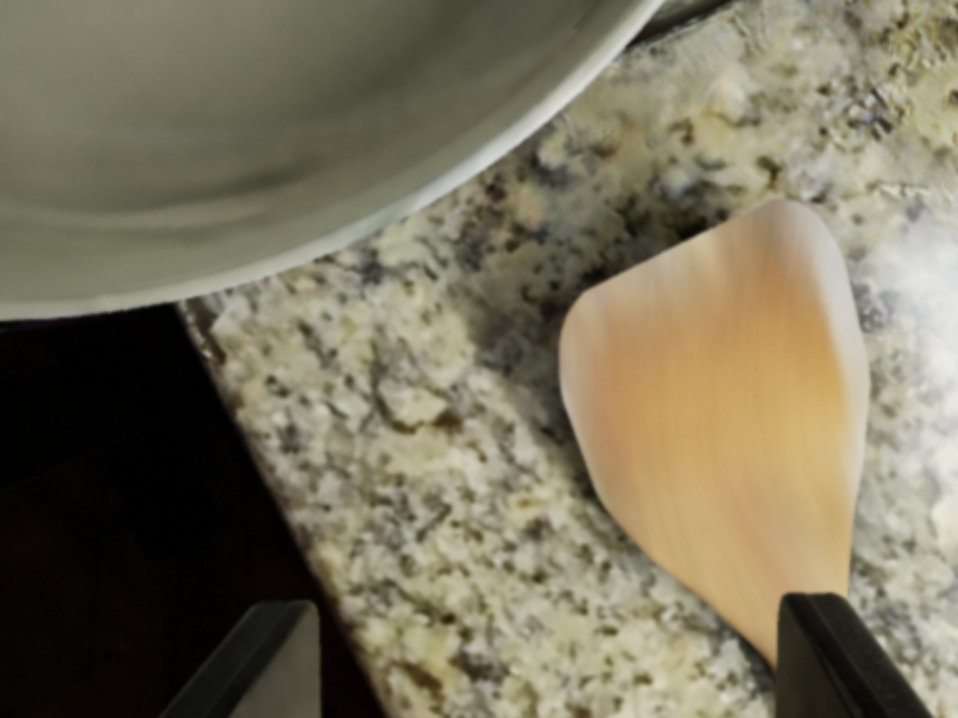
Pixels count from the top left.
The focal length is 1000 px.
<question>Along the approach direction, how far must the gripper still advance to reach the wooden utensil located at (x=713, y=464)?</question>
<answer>18.1 cm</answer>
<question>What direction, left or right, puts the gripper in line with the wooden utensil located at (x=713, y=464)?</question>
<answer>right</answer>
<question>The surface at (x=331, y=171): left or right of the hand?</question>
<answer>left</answer>
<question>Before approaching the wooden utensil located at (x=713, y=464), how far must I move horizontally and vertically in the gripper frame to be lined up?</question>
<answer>right: 4.3 cm / down: 2.3 cm</answer>
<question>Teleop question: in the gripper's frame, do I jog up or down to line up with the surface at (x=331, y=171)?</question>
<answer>up</answer>
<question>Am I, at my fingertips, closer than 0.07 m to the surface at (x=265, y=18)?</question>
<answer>no</answer>
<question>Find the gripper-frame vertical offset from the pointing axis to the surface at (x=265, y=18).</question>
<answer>up: 9.1 cm</answer>
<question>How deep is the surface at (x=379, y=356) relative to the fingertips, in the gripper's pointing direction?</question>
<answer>18.7 cm</answer>
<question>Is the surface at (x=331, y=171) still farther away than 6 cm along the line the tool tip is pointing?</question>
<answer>yes</answer>
